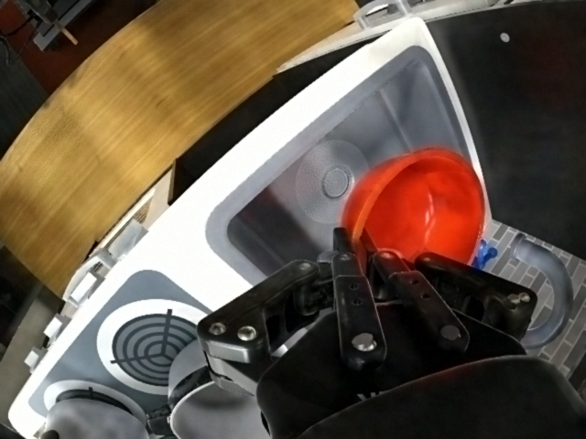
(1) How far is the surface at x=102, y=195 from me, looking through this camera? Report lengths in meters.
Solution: Roughly 0.594 m.
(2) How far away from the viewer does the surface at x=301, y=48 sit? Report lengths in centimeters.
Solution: I'd say 65.9 cm.
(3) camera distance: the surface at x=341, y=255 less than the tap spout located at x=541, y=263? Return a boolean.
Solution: True
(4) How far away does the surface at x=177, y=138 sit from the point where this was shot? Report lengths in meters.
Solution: It's 0.627 m away.
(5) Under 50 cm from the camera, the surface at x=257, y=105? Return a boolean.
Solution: False
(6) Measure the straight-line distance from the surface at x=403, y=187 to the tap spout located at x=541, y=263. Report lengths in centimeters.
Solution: Roughly 12.9 cm in a straight line.
